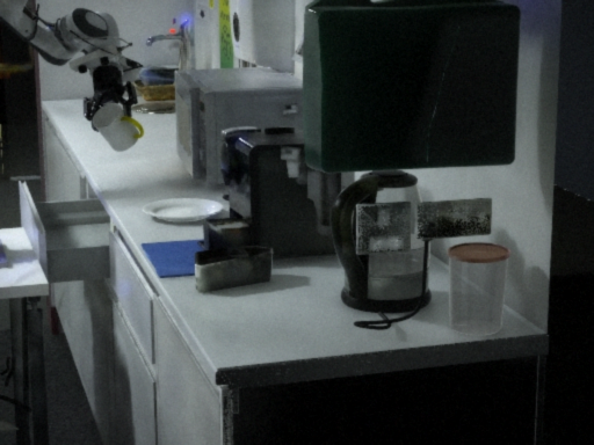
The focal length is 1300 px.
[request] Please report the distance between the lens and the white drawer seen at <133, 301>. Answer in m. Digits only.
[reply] 2.9
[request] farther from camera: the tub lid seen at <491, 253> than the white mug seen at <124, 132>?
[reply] no
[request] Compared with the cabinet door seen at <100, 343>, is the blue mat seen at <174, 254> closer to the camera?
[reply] yes
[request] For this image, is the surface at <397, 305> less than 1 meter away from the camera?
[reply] no
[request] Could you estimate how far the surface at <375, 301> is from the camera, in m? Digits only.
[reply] 2.3
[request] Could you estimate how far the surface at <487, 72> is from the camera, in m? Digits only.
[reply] 2.1
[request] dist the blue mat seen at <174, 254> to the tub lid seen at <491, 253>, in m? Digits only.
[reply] 0.8
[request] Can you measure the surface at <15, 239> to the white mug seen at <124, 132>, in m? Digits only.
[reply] 0.4
